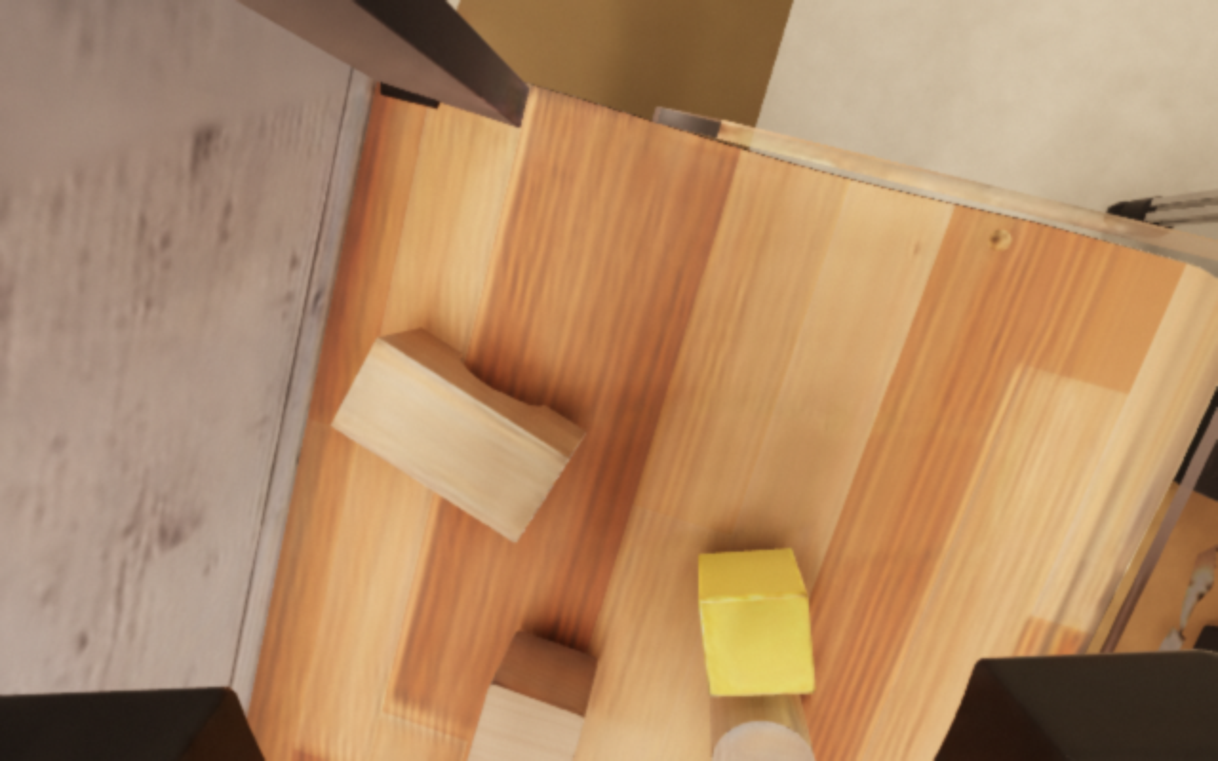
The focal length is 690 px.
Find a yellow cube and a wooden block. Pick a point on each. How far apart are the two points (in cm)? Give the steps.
Yellow cube: pixel (758, 596), depth ≈ 18.1 cm
Wooden block: pixel (467, 449), depth ≈ 18.4 cm
Gap in the image plane ≈ 8.6 cm
Depth gap = 18.4 - 18.1 = 0.3 cm
Total distance = √(gap in the image plane² + depth gap²) = √(8.6² + 0.3²) = 8.6 cm
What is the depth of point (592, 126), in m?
0.195
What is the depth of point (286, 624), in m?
0.235
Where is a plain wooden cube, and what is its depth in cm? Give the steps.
Pixel: (539, 693)
Edges: (487, 693), (583, 721)
Apparent size = √((583 - 487)² + (721 - 693)²) = 100 px
Physical size ≈ 2.8 cm
Depth = focal length · physical size / apparent size = 690 · 2.8 / 100 = 19.3 cm
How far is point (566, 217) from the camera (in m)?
0.200
